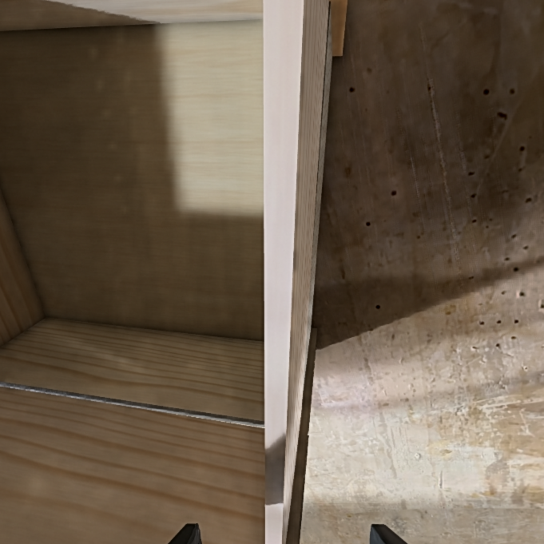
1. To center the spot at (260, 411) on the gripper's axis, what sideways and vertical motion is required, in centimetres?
1.3 cm left, 2.8 cm down.
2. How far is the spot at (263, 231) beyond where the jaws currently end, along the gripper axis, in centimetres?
~20.6 cm.
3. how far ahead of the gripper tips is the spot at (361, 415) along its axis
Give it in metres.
~0.270 m.
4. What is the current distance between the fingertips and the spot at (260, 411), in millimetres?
~158 mm.
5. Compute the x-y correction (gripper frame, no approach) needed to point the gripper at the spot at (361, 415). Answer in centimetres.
10.7 cm right, 8.8 cm down.
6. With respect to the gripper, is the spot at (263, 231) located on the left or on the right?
Left.
